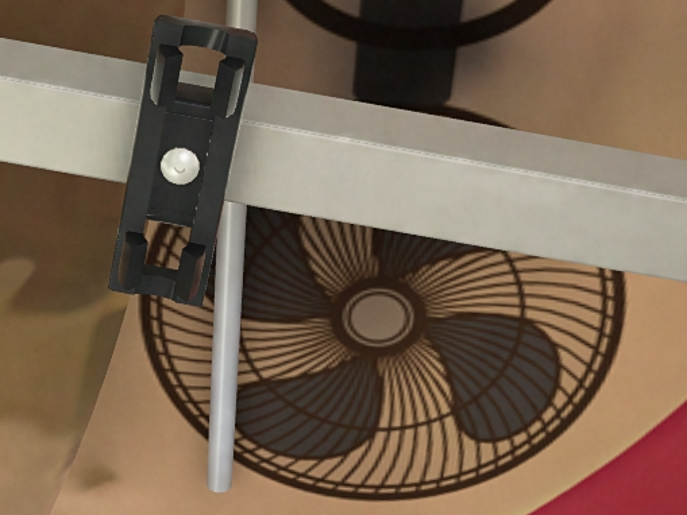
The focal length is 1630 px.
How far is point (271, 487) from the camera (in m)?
0.48
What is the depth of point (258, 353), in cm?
45.5
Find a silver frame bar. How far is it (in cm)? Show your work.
Position in the image: (585, 189)
Edges: (121, 292), (169, 15)
Apparent size = √((169 - 121)² + (292 - 15)²) = 281 px
Actual size ≈ 4.2 cm
Distance = focal length × actual size / apparent size = 1630 × 4.2 / 281 = 24.4 cm
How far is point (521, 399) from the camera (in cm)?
45.5
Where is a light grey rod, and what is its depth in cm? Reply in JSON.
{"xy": [232, 246], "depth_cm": 42.5}
